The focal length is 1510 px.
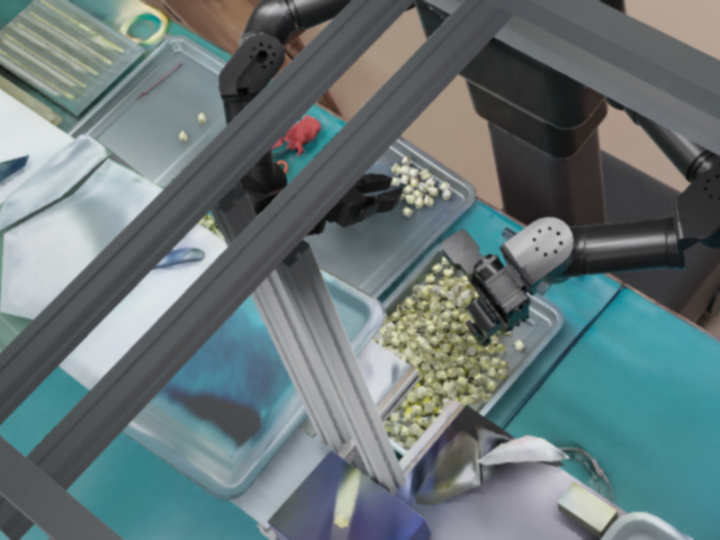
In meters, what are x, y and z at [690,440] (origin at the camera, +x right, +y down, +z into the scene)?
(0.548, 0.283, 2.496)

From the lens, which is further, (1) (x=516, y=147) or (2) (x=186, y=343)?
(1) (x=516, y=147)

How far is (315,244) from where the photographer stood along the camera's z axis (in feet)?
9.323

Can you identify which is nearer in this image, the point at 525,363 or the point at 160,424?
the point at 160,424

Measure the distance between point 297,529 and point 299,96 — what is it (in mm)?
688

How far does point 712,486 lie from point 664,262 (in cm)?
44.6

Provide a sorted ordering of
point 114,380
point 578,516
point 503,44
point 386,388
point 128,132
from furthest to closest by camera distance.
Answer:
point 128,132
point 503,44
point 386,388
point 578,516
point 114,380

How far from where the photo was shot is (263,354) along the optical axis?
90.89 inches

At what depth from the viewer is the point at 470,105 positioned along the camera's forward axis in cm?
386.6

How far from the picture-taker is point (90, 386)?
2.353 metres

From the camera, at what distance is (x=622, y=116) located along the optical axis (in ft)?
12.331

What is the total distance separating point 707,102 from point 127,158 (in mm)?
1691

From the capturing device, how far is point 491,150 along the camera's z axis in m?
3.779

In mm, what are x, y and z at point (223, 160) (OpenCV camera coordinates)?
(-151, -121, 1668)

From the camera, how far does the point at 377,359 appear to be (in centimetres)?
228.5

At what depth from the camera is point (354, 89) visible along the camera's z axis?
396.5cm

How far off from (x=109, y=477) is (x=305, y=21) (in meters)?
0.867
